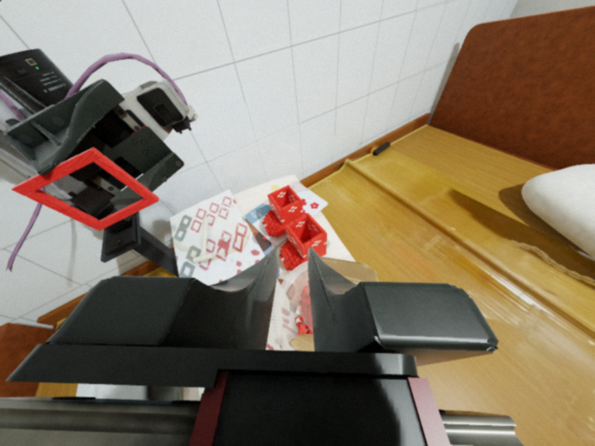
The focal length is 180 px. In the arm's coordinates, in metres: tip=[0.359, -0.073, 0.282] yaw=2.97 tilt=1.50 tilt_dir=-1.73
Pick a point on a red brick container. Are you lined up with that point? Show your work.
Red brick container: pixel (286, 197)
Spot straight below the gripper: (311, 311)
Gap right in the picture ≈ -0.062 m
Gap up in the picture ≈ 0.285 m
Picture right, in the arm's axes = (cos(yaw), sin(yaw)) = (cos(2.97), sin(2.97)) = (-0.985, 0.171)
Picture up, in the arm's axes = (-sin(yaw), cos(yaw)) = (-0.171, -0.985)
Move = gap right × picture right + gap up × picture up = -0.062 × (-0.985, 0.171) + 0.285 × (-0.171, -0.985) = (0.012, -0.291) m
New position = tip + move = (0.359, -0.073) + (0.012, -0.291) = (0.371, -0.364) m
Length of the move = √(0.012² + (-0.291)²) = 0.291 m
Lined up (within 0.02 m)? 0.291 ≥ 0.02, so no
